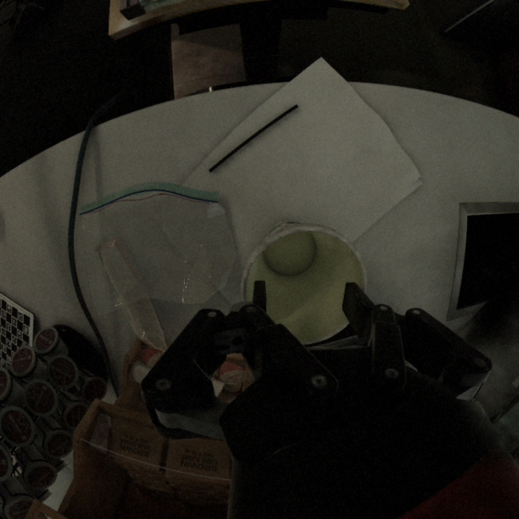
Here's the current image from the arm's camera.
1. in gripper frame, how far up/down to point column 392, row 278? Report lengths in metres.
down: 0.040 m
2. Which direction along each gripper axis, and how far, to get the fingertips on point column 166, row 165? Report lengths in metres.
left: 0.137 m; up: 0.098 m; forward: 0.123 m
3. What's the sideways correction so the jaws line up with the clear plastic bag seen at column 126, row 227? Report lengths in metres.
left: 0.180 m
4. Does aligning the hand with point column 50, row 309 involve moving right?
no
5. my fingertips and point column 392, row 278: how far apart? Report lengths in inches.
around 7.5 in
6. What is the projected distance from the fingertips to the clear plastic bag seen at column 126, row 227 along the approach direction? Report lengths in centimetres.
around 9.7 cm
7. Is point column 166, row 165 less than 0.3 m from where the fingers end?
yes
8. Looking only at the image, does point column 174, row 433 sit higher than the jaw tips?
no
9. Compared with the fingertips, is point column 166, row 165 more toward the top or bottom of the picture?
top
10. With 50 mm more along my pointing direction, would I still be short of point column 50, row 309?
yes
